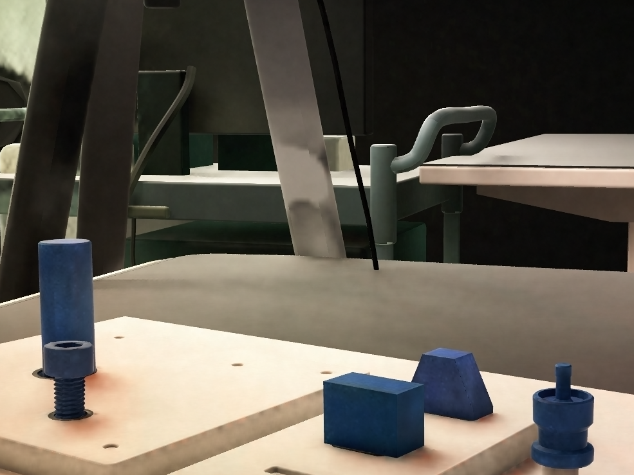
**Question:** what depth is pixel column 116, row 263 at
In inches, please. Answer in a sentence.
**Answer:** The range from the camera to pixel column 116, row 263 is 28.7 inches.

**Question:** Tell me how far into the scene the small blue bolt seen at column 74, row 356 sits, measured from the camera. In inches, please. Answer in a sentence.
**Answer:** The picture puts the small blue bolt seen at column 74, row 356 at a depth of 11.6 inches.

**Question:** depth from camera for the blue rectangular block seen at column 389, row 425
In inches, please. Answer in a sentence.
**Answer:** Along the camera's viewing axis, the blue rectangular block seen at column 389, row 425 is 10.4 inches out.

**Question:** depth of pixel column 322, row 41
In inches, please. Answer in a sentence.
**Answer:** Looking through the camera, pixel column 322, row 41 is about 59.4 inches away.

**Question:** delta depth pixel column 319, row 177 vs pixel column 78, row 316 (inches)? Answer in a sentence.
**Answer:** The distance from the camera to pixel column 319, row 177 exceeds that to pixel column 78, row 316 by 13.7 inches.

